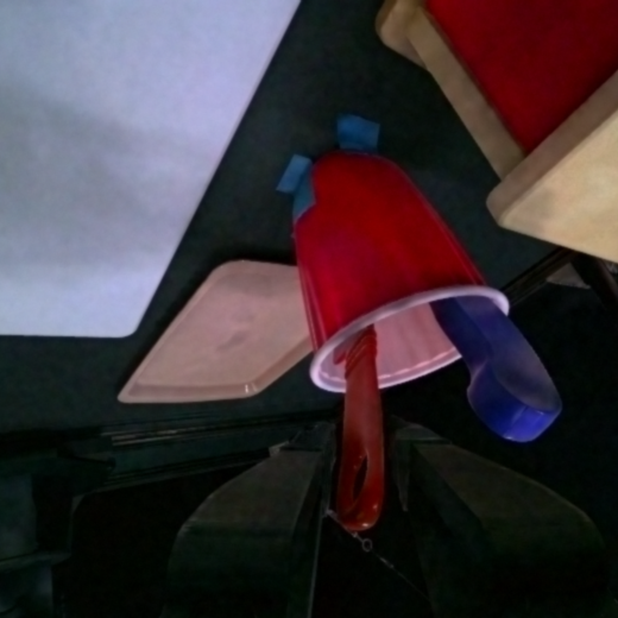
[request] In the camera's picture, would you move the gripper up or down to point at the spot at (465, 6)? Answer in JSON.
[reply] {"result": "up"}
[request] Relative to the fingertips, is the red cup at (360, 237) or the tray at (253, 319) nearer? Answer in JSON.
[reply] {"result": "red cup"}
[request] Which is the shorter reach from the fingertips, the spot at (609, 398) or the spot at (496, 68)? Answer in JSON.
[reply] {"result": "spot at (496, 68)"}
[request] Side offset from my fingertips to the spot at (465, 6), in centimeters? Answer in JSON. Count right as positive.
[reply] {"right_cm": 3.9}
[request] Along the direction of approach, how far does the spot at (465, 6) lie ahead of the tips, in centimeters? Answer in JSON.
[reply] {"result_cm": 6.0}
